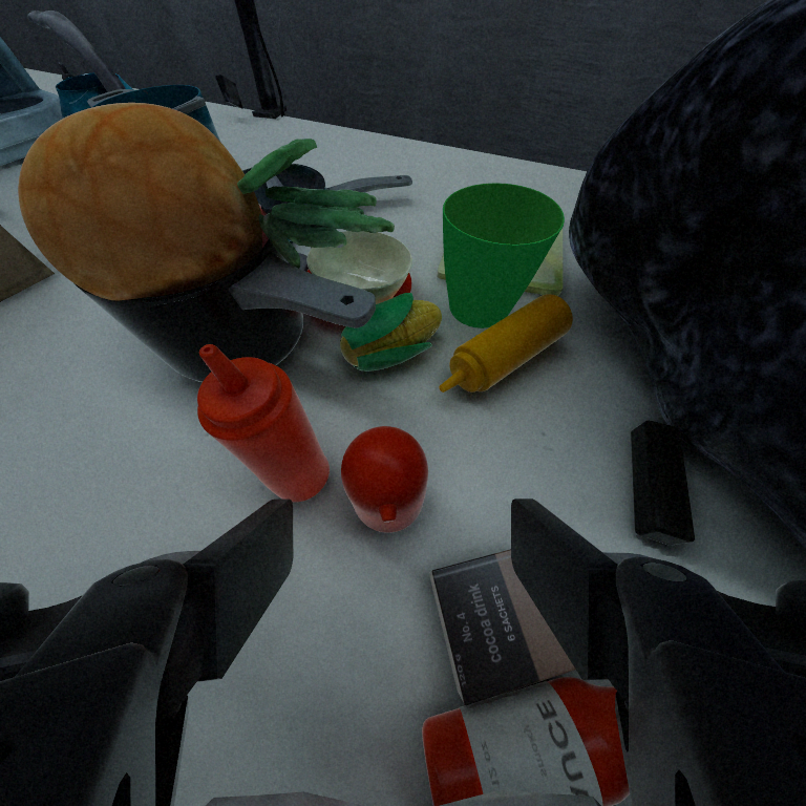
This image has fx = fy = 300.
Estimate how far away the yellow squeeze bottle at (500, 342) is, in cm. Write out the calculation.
Real size ≈ 3.4 cm
Edge pixels: (491, 326), (517, 368)
Size in the image = √((517 - 491)² + (368 - 326)²) = 49 px
Distance from the camera = focal length × real size / size in the image = 300 × 3.4 / 49 = 20.8 cm
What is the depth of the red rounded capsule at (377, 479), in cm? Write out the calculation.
Real size ≈ 3.8 cm
Edge pixels: (342, 479), (427, 479)
Size in the image = 427 - 342 = 85 px
Distance from the camera = focal length × real size / size in the image = 300 × 3.8 / 85 = 13.4 cm
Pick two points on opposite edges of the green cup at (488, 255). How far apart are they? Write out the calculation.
Real size ≈ 6.6 cm
Edge pixels: (444, 255), (546, 255)
Size in the image = 546 - 444 = 102 px
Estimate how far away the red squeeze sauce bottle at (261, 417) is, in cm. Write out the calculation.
Real size ≈ 3.5 cm
Edge pixels: (230, 452), (292, 384)
Size in the image = √((292 - 230)² + (452 - 384)²) = 92 px
Distance from the camera = focal length × real size / size in the image = 300 × 3.5 / 92 = 11.4 cm
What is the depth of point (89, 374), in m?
0.23
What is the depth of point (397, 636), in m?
0.14
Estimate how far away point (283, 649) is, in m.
0.14
